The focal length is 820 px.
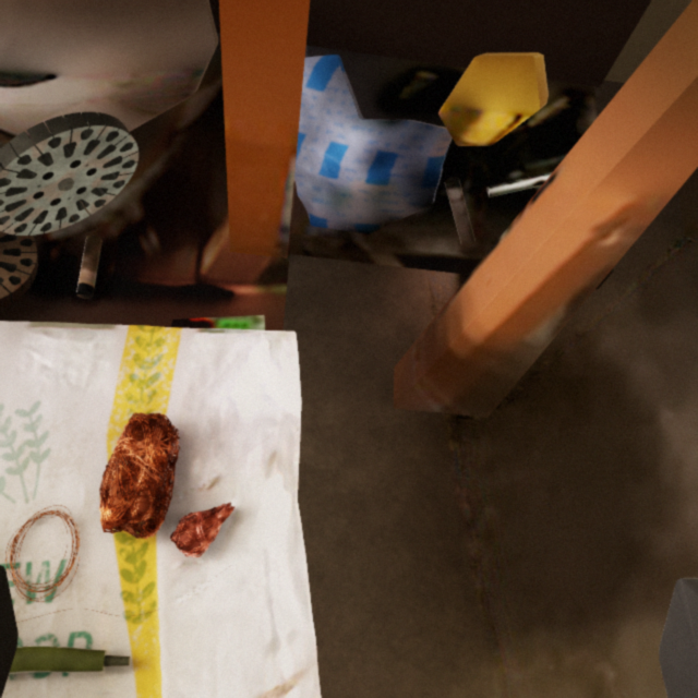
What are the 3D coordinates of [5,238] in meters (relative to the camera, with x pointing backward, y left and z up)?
(-0.699, 0.291, 0.094)

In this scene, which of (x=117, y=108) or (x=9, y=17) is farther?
(x=117, y=108)

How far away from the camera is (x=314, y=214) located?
30.30 inches

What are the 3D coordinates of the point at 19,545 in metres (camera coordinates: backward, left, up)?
(-0.519, 0.208, -0.124)

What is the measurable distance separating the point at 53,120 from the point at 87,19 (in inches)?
4.23

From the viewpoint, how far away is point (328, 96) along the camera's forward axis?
763 millimetres

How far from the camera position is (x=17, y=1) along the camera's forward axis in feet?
2.12

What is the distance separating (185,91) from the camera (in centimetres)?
73.5

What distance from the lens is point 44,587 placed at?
0.51 metres

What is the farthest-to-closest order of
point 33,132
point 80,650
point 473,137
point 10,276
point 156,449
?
point 473,137
point 10,276
point 33,132
point 156,449
point 80,650

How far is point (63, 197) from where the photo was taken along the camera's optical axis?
2.236ft

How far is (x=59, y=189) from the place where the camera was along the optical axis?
664 millimetres

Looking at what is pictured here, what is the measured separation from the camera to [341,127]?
29.63 inches

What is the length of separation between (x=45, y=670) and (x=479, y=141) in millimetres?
550

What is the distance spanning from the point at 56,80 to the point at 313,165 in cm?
23.1

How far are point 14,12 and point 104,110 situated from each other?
9.5cm

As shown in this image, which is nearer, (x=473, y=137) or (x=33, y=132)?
(x=33, y=132)
